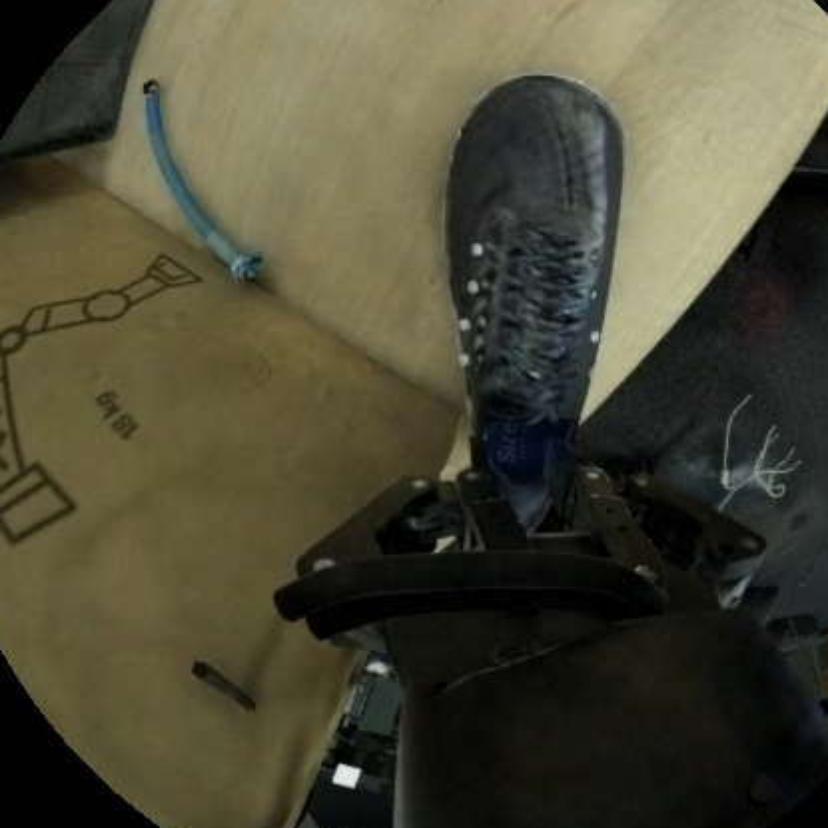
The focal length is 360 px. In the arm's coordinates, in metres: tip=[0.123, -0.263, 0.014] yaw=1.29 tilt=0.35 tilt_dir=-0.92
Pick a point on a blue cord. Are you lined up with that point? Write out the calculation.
Blue cord: pixel (248, 262)
Where the gripper would land: (521, 399)
Error right in the picture ≈ -0.179 m
Error up in the picture ≈ 0.076 m
Picture right, in the arm's axes = (cos(yaw), sin(yaw)) = (cos(1.29), sin(1.29)) = (0.277, 0.961)
Picture up, in the arm's axes = (-sin(yaw), cos(yaw)) = (-0.961, 0.277)
Move = error right × picture right + error up × picture up = -0.179 × (0.277, 0.961) + 0.076 × (-0.961, 0.277) = (-0.123, -0.151) m
New position = tip + move = (0.123, -0.263) + (-0.123, -0.151) = (0.000, -0.414) m
Length of the move = √((-0.123)² + (-0.151)²) = 0.195 m
Lined up (within 0.02 m)? 0.195 ≥ 0.02, so no
